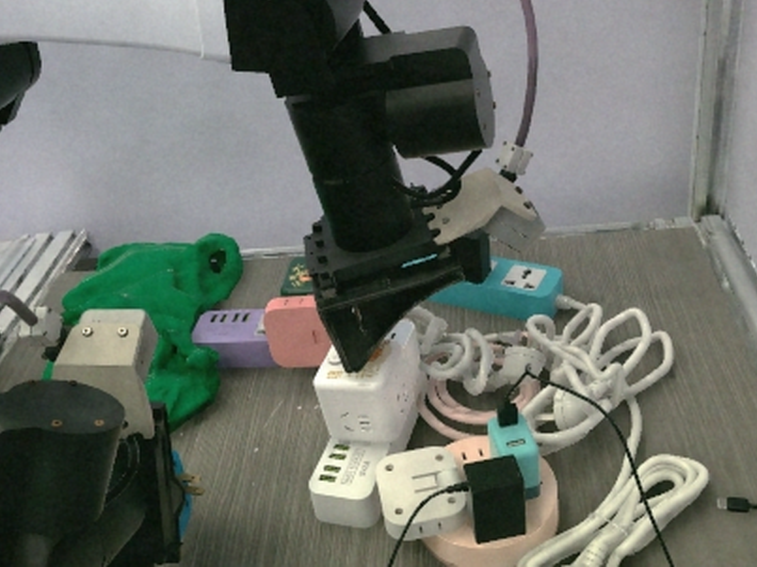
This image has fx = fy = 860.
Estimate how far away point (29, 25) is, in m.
0.518
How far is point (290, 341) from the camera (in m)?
0.735
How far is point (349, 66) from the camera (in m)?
0.488
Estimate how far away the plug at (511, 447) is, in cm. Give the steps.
Physical span: about 6.2 cm
Endpoints: (496, 416), (537, 497)
Span in pixels = sqrt((537 - 496)^2 + (497 - 416)^2) = 91 px
Depth = focal length * physical span / span in pixels = 860 * 6.2 / 91 = 58.6 cm
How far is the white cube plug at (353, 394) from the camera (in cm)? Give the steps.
Physical span: about 7.5 cm
Endpoints: (318, 398), (412, 388)
Span in pixels = sqrt((412 - 318)^2 + (398 - 388)^2) = 95 px
Depth = focal length * physical span / span in pixels = 860 * 7.5 / 95 = 67.9 cm
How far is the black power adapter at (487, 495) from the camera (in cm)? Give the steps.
Physical span: about 5.6 cm
Endpoints: (480, 460), (497, 540)
Span in pixels = sqrt((497 - 480)^2 + (540 - 460)^2) = 82 px
Depth = focal length * physical span / span in pixels = 860 * 5.6 / 82 = 58.7 cm
